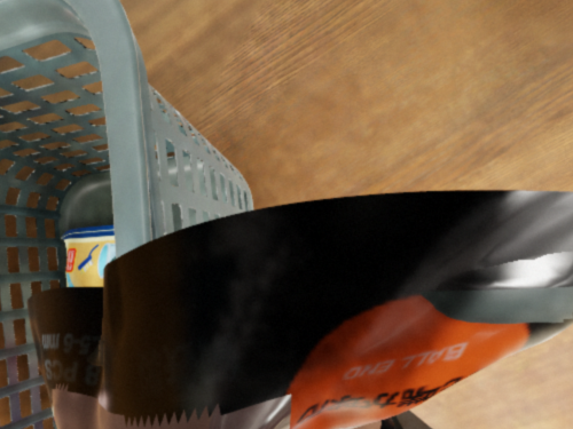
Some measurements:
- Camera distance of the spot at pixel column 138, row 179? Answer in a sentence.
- As far as I can tell, the spot at pixel column 138, row 179 is 17.2 cm from the camera.
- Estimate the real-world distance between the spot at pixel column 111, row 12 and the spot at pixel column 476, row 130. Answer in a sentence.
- The straight-line distance between the spot at pixel column 111, row 12 and the spot at pixel column 476, row 130 is 33.0 cm.
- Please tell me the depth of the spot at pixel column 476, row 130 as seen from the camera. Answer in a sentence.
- The depth of the spot at pixel column 476, row 130 is 40.9 cm.
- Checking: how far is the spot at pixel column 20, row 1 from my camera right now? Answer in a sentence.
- Relative to the camera, the spot at pixel column 20, row 1 sits at a depth of 20.9 cm.
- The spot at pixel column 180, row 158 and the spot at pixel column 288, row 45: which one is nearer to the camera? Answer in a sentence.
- For the spot at pixel column 180, row 158 versus the spot at pixel column 288, row 45, closer to the camera is the spot at pixel column 180, row 158.
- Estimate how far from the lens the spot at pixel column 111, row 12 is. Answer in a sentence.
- The range from the camera to the spot at pixel column 111, row 12 is 18.0 cm.
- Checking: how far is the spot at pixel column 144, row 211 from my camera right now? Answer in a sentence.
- The spot at pixel column 144, row 211 has a depth from the camera of 17.1 cm.
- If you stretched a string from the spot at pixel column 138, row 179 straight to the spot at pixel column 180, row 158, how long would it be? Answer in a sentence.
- A straight line from the spot at pixel column 138, row 179 to the spot at pixel column 180, row 158 would be 8.8 cm long.
